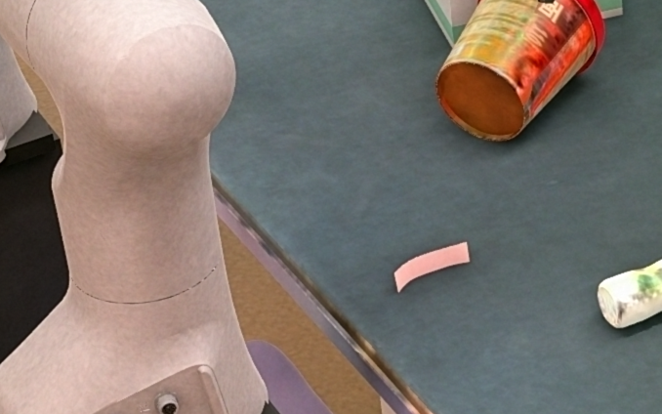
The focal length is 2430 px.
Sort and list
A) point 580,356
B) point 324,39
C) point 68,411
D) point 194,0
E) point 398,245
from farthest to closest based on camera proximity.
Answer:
point 324,39 → point 398,245 → point 580,356 → point 68,411 → point 194,0

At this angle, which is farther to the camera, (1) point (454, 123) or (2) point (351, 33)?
(2) point (351, 33)

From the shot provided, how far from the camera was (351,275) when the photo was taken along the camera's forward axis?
195.0 cm

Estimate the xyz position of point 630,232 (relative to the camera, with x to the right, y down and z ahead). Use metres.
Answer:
(0.240, 0.021, 1.958)

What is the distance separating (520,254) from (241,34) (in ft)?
1.509

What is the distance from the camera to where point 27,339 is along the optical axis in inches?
69.77

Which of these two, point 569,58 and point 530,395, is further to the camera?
point 569,58

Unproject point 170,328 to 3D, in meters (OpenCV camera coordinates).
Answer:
(-0.113, 0.085, 1.709)

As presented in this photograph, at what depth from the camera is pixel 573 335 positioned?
6.086 feet

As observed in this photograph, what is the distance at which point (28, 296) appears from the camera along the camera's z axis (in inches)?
88.27

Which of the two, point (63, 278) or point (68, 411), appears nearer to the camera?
point (68, 411)

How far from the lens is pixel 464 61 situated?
2044 millimetres

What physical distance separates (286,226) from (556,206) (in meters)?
0.223

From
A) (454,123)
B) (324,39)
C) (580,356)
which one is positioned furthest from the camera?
(324,39)

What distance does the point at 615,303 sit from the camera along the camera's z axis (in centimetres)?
183.4

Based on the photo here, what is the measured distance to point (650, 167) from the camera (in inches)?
80.00

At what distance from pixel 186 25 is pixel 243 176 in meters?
0.563

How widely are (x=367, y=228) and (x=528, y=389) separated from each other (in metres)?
0.255

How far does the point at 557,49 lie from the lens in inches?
81.48

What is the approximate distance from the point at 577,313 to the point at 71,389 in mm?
409

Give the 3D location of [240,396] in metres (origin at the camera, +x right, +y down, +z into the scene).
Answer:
(-0.066, 0.138, 1.767)

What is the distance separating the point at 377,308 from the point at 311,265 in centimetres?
8.4

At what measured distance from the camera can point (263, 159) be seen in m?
2.107
